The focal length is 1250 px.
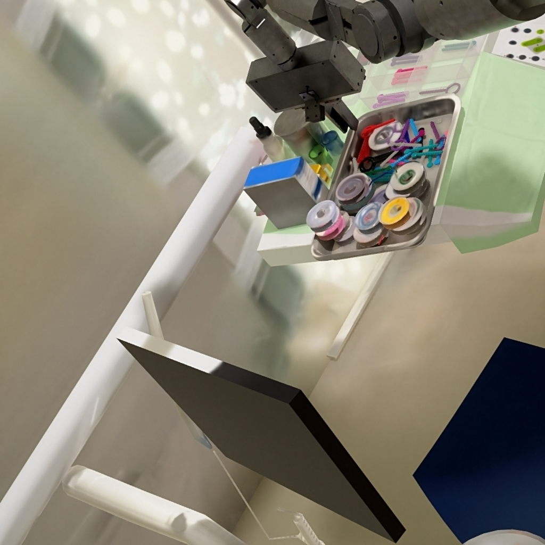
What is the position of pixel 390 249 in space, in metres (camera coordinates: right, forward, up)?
(0.173, 1.837, 0.033)

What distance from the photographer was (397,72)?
2.130m

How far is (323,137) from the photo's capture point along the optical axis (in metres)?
2.093

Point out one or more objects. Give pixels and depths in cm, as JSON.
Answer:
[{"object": "blue topped box", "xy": [276, 187], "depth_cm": 196.9}, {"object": "monitor", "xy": [266, 415], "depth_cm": 152.0}, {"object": "elastic chain spool", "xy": [405, 181], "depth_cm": 189.1}]

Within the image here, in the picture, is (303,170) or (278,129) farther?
(278,129)

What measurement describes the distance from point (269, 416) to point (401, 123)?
2.323 ft

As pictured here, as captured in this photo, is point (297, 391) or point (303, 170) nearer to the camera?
point (297, 391)

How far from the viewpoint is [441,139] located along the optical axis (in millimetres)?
1951

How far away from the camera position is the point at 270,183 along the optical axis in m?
1.965

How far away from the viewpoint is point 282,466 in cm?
167.1

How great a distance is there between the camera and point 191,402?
1750 mm

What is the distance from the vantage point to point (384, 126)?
204.6 cm

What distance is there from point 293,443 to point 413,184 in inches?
20.38

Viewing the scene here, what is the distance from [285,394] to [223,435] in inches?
14.23

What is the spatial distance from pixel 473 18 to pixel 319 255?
0.618 metres

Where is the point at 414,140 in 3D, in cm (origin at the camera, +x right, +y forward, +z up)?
(22.5, 198.5, 21.0)

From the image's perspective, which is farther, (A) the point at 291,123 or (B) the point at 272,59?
(A) the point at 291,123

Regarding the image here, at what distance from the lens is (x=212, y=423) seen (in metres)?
1.760
